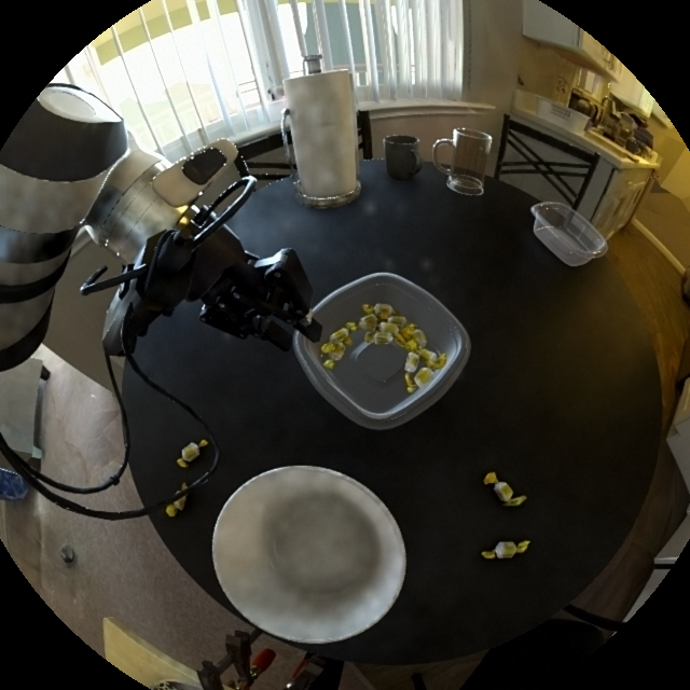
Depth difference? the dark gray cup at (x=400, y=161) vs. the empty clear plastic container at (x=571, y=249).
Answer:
about 176mm
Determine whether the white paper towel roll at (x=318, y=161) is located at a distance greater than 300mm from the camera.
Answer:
yes
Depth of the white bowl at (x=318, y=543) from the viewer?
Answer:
about 224mm
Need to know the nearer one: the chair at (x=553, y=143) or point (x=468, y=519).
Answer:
point (x=468, y=519)
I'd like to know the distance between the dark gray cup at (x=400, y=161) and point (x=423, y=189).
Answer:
about 88mm
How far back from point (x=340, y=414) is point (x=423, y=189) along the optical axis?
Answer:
about 258mm
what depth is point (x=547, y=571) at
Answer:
about 170mm
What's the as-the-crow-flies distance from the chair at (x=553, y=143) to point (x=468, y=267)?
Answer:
about 1089mm
